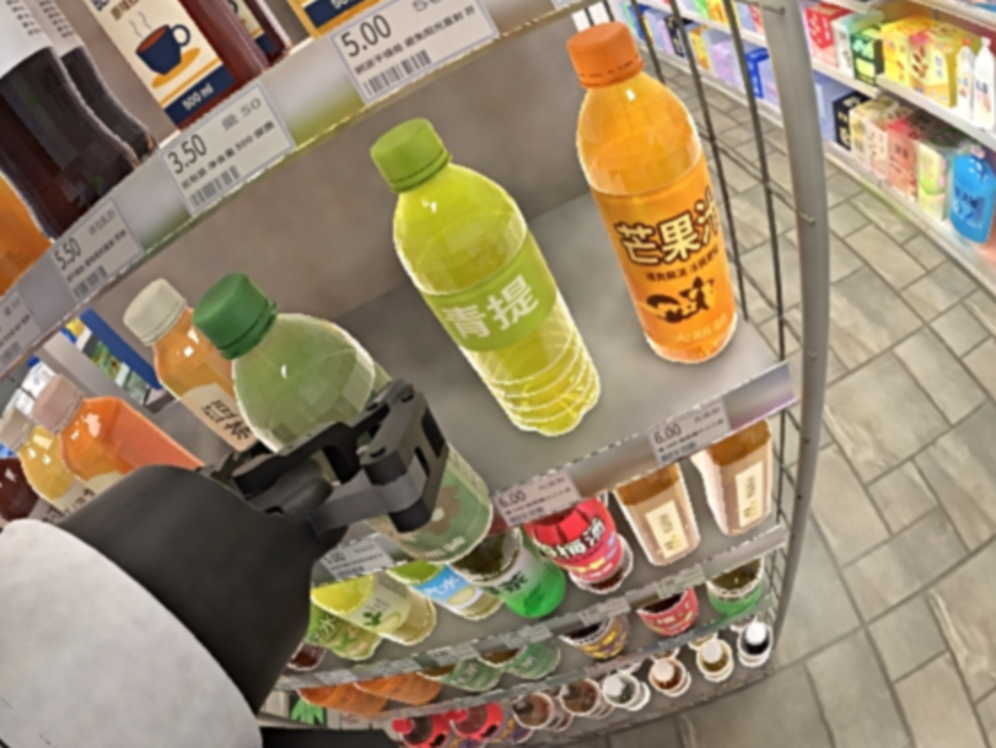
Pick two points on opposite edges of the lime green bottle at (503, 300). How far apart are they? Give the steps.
Physical span ≈ 6.1 cm
Edges: (450, 333), (551, 271)
Span in pixels = sqrt((551 - 450)^2 + (333 - 271)^2) = 119 px
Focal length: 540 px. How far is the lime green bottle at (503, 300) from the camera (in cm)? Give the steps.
Depth = focal length * physical span / span in pixels = 540 * 6.1 / 119 = 27.7 cm
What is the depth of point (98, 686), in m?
0.064
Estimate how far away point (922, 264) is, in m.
1.225
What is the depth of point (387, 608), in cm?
46.3
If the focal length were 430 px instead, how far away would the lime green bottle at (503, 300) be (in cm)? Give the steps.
Depth = focal length * physical span / span in pixels = 430 * 6.1 / 119 = 22.0 cm
